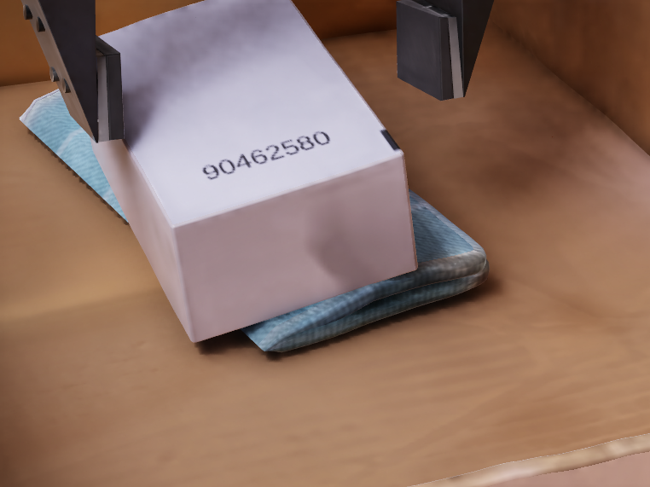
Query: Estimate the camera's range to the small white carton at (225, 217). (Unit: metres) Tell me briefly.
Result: I'd say 0.489 m.
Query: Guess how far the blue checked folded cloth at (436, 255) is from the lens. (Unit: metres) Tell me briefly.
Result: The camera is 0.525 m from the blue checked folded cloth at (436, 255).
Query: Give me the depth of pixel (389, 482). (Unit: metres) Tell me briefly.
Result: Somewhere near 0.469 m.
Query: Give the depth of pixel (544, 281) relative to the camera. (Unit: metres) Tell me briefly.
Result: It's about 0.545 m away.
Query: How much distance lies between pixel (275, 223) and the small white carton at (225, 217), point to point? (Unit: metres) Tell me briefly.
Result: Around 0.012 m.
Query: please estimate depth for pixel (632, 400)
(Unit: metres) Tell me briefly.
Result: 0.500 m, roughly.
